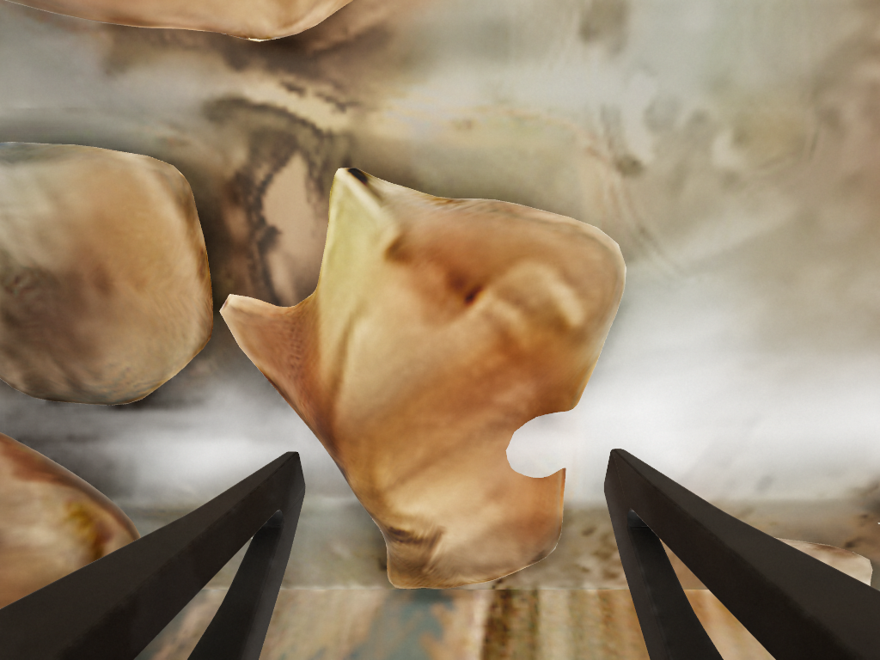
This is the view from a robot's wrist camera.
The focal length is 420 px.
Getting the TCP in line with the point at x=283, y=29 takes 1 inch to the left and 4 inches up.
To touch the point at x=90, y=117, the robot must shift its gripper 3 inches to the left, 3 inches up and 1 inch forward.
Distance from the fingertips to the point at x=837, y=25: 5 inches.
